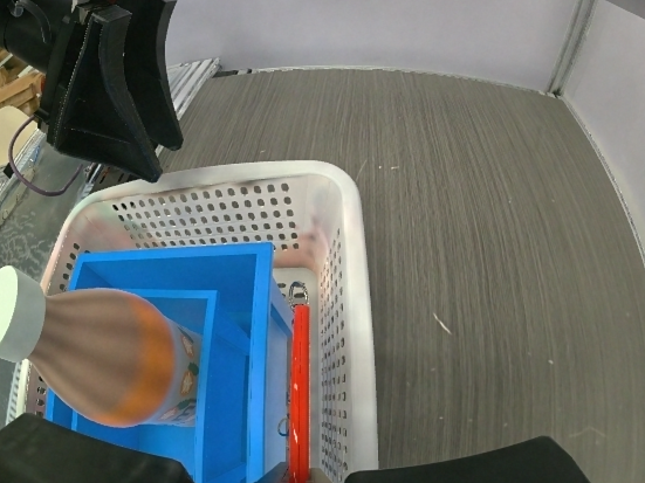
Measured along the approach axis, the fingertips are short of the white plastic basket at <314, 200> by 0.148 m.
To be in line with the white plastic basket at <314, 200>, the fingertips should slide 0.006 m right.
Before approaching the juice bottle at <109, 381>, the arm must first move 0.086 m left and 0.025 m up.
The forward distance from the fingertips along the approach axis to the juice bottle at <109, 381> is 0.010 m.
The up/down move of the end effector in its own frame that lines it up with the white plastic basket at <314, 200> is 0.092 m up.
